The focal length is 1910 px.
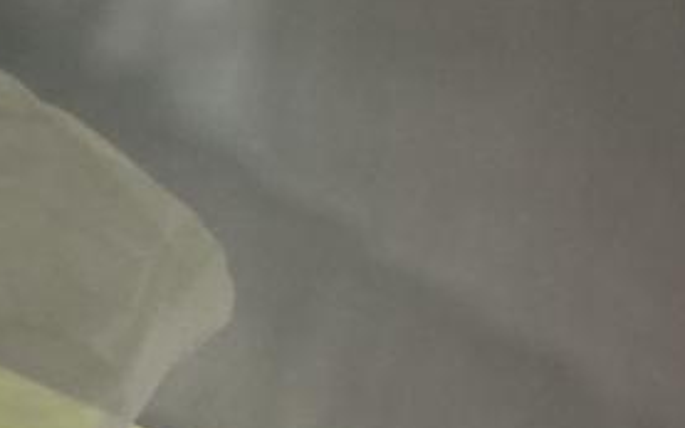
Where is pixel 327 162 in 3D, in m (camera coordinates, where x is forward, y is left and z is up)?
(0.621, 0.005, 0.017)

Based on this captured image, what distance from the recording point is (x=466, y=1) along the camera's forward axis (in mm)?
691

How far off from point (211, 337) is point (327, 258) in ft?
0.172

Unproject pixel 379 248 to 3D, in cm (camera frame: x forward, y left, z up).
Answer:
(60.4, -1.2, -1.1)

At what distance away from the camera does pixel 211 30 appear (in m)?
0.643

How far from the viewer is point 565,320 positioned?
0.608 metres

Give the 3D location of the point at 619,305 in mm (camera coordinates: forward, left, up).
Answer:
(619, -89, -30)

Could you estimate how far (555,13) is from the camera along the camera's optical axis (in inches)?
27.58

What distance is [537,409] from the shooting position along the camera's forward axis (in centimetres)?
58.2

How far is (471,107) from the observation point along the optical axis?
0.657 metres

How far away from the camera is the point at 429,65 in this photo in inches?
26.13

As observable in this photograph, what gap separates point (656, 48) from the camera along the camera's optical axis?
0.705 meters

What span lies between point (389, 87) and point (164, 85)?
8.0 centimetres

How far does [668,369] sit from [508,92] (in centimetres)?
11.8

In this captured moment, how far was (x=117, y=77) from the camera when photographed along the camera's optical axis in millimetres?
617
